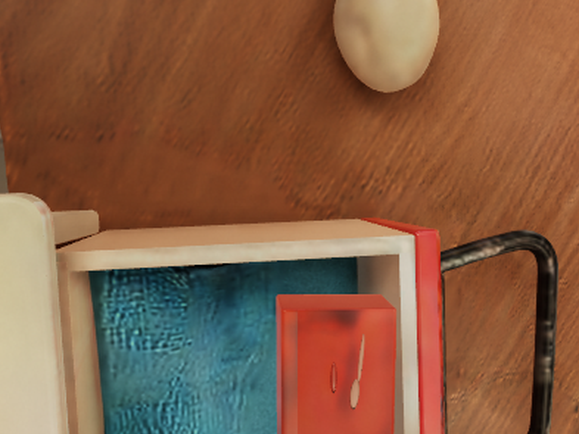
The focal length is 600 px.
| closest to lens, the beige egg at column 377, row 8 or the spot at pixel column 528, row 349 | The beige egg at column 377, row 8. |
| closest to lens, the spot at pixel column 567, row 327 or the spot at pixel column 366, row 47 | The spot at pixel column 366, row 47. |
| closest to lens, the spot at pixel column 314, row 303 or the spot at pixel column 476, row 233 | The spot at pixel column 314, row 303. |
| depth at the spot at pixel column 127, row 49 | 26 cm. |
